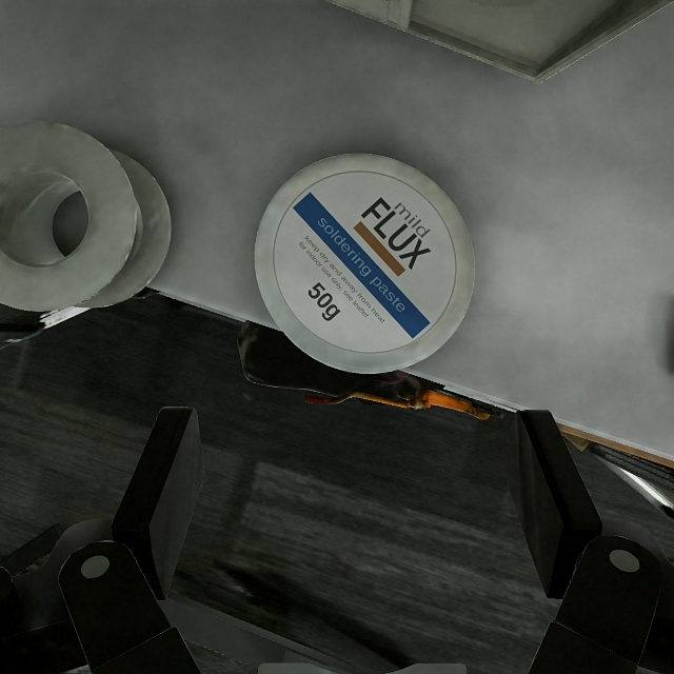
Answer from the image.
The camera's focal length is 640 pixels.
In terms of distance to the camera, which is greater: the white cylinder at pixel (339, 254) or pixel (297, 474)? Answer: pixel (297, 474)
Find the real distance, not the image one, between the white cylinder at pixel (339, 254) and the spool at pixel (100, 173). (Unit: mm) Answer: about 70 mm
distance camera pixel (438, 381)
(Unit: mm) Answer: about 210 mm
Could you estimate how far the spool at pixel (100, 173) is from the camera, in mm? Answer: about 177 mm
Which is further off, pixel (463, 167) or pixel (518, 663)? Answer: pixel (518, 663)
